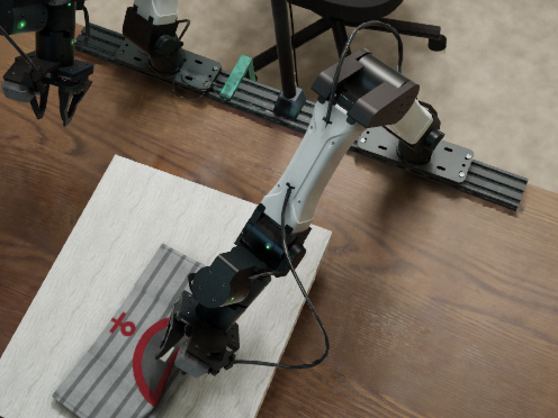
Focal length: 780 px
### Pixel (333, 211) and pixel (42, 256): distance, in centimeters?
About 52 cm

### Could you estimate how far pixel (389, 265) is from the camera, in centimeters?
About 134 cm

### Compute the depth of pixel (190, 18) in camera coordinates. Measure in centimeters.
About 252 cm

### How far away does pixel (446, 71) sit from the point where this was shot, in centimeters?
About 237 cm

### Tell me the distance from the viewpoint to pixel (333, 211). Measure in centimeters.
About 139 cm

